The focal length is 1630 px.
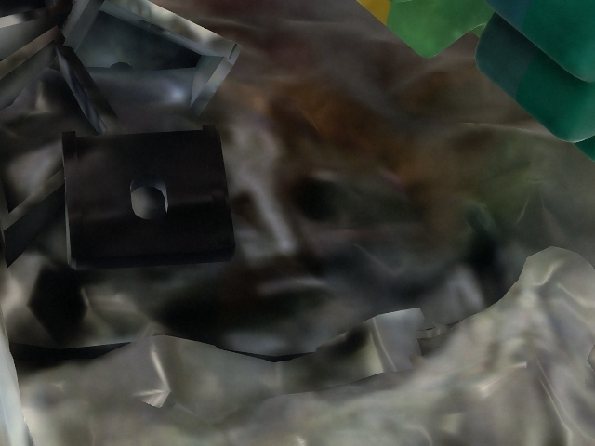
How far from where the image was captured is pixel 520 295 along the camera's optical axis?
38.6 cm

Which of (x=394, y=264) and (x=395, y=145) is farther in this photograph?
(x=395, y=145)

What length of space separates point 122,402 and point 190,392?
1.5 centimetres

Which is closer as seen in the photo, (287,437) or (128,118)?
(287,437)

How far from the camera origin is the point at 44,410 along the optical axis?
13.89 inches

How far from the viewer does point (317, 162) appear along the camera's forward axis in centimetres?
40.9

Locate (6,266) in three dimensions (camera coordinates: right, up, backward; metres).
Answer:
(-0.067, -0.010, -0.374)

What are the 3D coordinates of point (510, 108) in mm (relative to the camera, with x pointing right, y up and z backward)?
(59, 32, -451)

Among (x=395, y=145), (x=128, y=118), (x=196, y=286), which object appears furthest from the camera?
(x=395, y=145)

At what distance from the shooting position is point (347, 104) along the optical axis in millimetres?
430

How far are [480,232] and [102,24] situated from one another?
111 mm

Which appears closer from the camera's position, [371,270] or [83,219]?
[83,219]

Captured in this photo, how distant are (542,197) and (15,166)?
5.06 inches

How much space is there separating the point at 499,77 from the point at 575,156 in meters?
0.07

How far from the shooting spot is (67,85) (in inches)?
15.78

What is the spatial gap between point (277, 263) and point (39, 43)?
0.264 feet

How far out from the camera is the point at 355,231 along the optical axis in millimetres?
394

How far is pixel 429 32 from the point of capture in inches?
15.05

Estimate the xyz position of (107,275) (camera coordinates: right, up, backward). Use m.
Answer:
(-0.044, -0.012, -0.374)

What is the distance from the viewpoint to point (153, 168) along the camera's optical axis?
1.230 feet

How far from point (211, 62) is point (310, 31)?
0.209ft

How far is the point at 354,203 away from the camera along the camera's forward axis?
403mm

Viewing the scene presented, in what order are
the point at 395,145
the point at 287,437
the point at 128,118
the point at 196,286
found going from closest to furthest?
the point at 287,437, the point at 196,286, the point at 128,118, the point at 395,145
